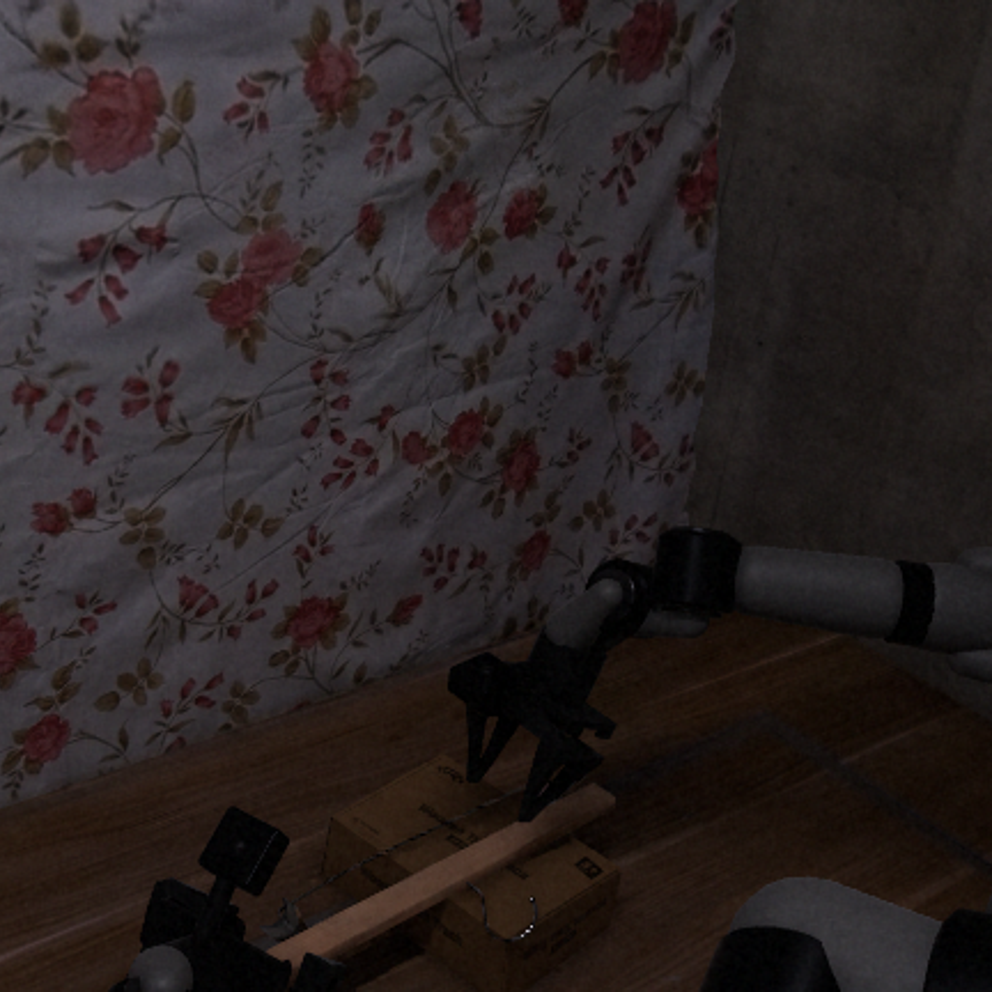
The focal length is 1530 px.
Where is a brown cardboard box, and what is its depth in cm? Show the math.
Position in the image: (575, 873)
Opposite edges: (445, 965), (622, 871)
Size in the image = sqrt((622 - 445)^2 + (965 - 871)^2) = 200 px
True size: about 16.7 cm
Distance = focal length * true size / size in the image = 1530 * 16.7 / 200 = 127.8 cm
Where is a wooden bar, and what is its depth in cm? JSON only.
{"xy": [398, 896], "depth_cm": 119.9}
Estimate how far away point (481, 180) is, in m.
1.45
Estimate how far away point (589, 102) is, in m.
1.50
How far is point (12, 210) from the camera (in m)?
1.14
